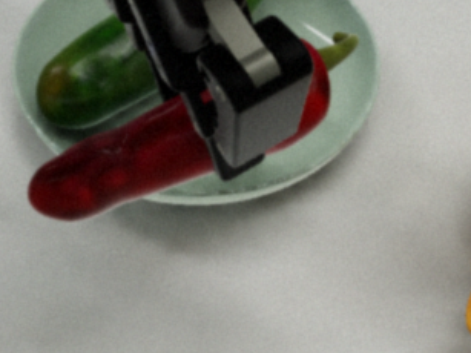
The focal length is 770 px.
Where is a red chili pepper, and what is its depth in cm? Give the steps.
Location: (103, 183)
Endpoints: (99, 133), (130, 201)
Size in pixels = sqrt((130 - 99)^2 + (201 - 133)^2) = 75 px
Real size: about 3.0 cm
Distance from the camera = focal length * real size / size in pixels = 770 * 3.0 / 75 = 30.8 cm
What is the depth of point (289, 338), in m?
0.353
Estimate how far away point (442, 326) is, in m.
0.360
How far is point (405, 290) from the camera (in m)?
0.370
